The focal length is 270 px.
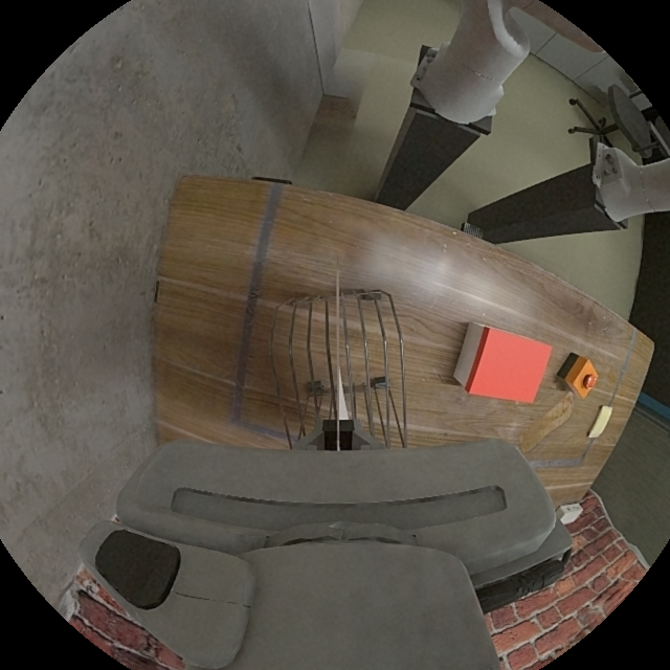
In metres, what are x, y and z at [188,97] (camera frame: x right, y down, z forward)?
(-0.284, -0.461, 0.325)

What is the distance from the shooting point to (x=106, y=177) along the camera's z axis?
250 mm

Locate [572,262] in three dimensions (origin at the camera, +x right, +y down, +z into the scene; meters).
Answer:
(1.523, -0.467, 1.220)

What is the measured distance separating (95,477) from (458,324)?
0.78 m

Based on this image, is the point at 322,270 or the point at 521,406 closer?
the point at 322,270

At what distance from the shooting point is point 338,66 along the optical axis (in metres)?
1.02

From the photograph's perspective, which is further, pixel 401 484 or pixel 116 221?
pixel 116 221

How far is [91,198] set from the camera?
240 mm

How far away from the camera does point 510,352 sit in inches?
15.60

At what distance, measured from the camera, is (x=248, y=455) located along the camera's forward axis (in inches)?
4.72

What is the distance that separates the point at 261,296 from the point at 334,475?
0.41 m

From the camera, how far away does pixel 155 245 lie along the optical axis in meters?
0.43

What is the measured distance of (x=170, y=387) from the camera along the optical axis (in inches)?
20.51

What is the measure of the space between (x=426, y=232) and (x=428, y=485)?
435mm

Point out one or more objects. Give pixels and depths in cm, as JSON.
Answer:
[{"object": "wire file holder", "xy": [383, 382], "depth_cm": 48.2}, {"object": "orange block", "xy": [579, 379], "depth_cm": 42.1}, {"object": "red lid", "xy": [499, 372], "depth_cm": 40.5}, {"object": "box", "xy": [467, 362], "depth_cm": 44.7}, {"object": "brownish clear adhesive wrap", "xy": [565, 409], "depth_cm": 50.5}]

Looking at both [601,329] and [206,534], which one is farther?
[601,329]

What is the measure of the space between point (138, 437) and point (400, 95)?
1871mm

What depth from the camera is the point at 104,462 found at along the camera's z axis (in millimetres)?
359
